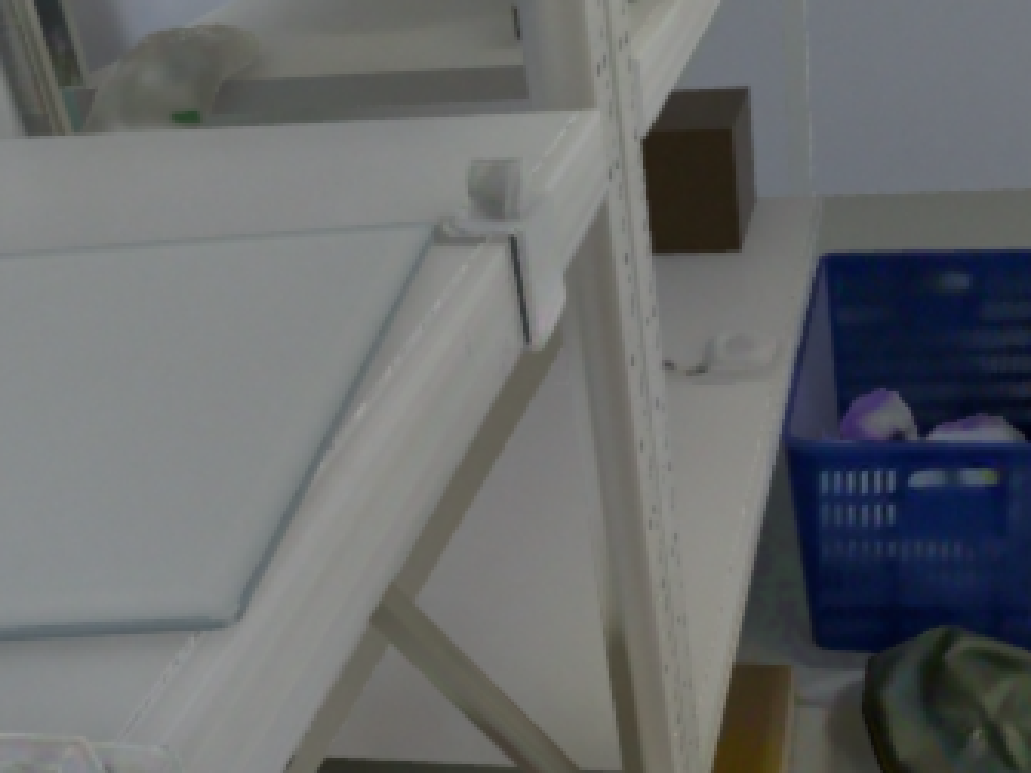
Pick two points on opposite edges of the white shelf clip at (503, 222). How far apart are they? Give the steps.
True size: about 8.3 cm
Opposite edges: (466, 166), (563, 313)
Size in the image = sqrt((563 - 466)^2 + (313 - 166)^2) = 176 px
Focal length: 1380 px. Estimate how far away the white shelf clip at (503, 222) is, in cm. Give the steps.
Distance = focal length * true size / size in the image = 1380 * 8.3 / 176 = 65.1 cm
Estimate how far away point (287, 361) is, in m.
0.492
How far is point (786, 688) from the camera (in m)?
1.614
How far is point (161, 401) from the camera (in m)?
0.472
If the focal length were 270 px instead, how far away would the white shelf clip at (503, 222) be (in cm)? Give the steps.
Distance = focal length * true size / size in the image = 270 * 8.3 / 176 = 12.7 cm
